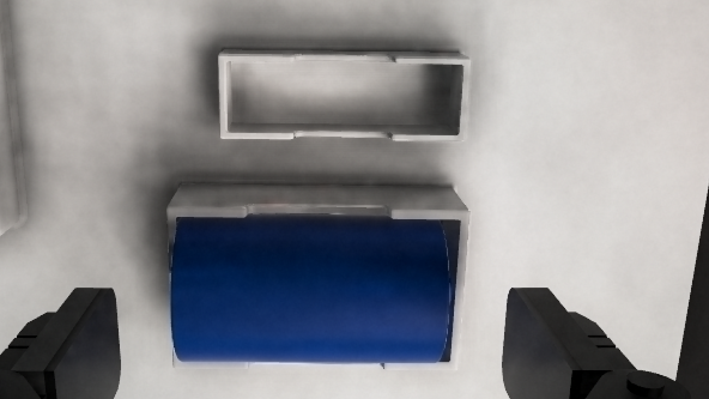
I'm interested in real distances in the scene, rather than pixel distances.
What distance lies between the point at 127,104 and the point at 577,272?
0.385 feet

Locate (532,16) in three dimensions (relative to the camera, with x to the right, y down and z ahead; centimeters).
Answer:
(4.0, -4.1, 17.8)

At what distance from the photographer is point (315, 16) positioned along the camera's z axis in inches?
6.86

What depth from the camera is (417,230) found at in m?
0.17

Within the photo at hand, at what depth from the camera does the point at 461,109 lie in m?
0.17

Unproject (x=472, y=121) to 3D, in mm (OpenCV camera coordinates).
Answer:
(27, -18, 183)

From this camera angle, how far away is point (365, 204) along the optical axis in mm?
169

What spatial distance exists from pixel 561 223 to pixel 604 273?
1.8cm

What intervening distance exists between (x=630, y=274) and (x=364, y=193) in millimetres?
72

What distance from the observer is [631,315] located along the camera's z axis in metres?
0.20

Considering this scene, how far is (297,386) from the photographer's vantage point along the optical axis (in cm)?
19.8

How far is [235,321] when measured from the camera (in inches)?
6.16

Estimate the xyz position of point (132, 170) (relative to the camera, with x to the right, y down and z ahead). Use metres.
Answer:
(-0.053, -0.007, 0.180)

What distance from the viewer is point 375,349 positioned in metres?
0.16

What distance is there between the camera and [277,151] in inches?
7.15
